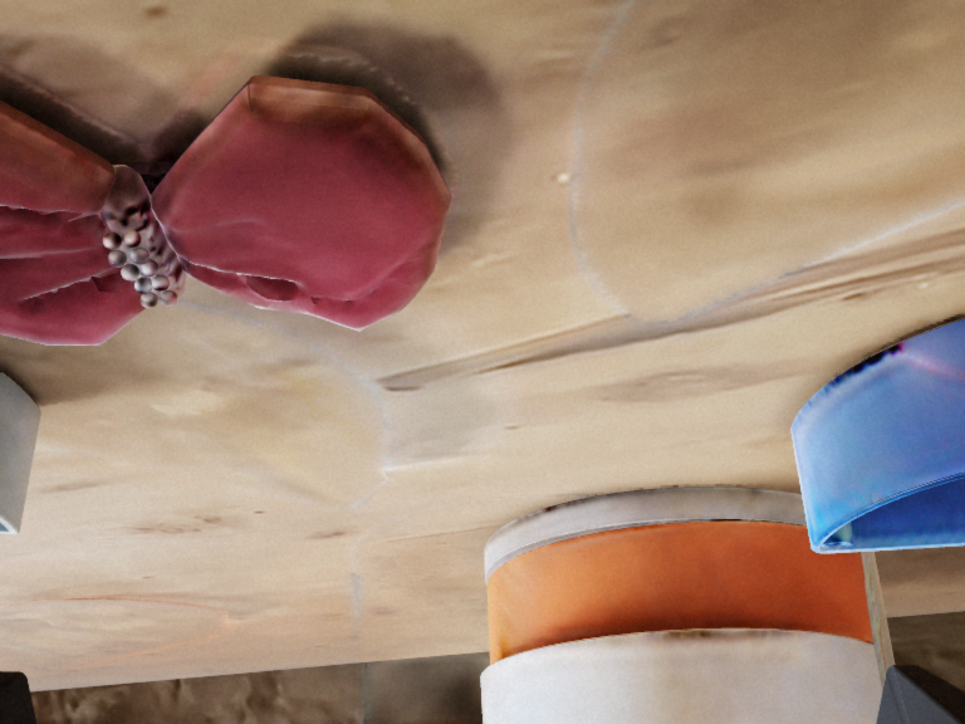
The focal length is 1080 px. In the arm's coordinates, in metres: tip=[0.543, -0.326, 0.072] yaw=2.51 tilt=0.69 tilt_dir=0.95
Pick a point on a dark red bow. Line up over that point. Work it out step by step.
Dark red bow: at (375, 221)
Spot straight below the gripper: (456, 197)
Offset right in the image ≈ -0.009 m
Offset up in the image ≈ 0.012 m, ignoring height (the point only appears below the landing spot because of the viewpoint)
Image right, in the arm's axes = (cos(yaw), sin(yaw)) = (cos(2.51), sin(2.51)) = (-0.807, 0.590)
Image up, in the arm's axes = (-sin(yaw), cos(yaw)) = (-0.590, -0.807)
Move = offset right * image right + offset up * image up = -0.009 * (-0.807, 0.590) + 0.012 * (-0.590, -0.807) = (0.000, -0.015) m
New position = tip + move = (0.543, -0.326) + (0.000, -0.015) = (0.543, -0.341) m
Length of the move = sqrt(0.000^2 + (-0.015)^2) = 0.015 m
Lined up already (within 0.02 m)? 0.015 < 0.02, so yes
